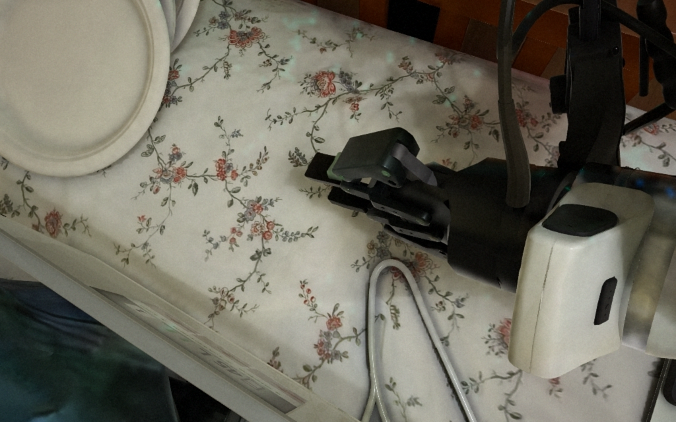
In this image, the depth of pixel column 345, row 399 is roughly 463 millimetres.
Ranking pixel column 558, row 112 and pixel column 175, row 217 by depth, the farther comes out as pixel column 175, row 217.
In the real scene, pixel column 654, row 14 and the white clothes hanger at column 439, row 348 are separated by 326 millimetres, point to point.
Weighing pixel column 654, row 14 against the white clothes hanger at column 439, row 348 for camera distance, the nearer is pixel column 654, row 14.
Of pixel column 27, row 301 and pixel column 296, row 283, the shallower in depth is pixel column 27, row 301.
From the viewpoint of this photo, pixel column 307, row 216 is 503 millimetres away.
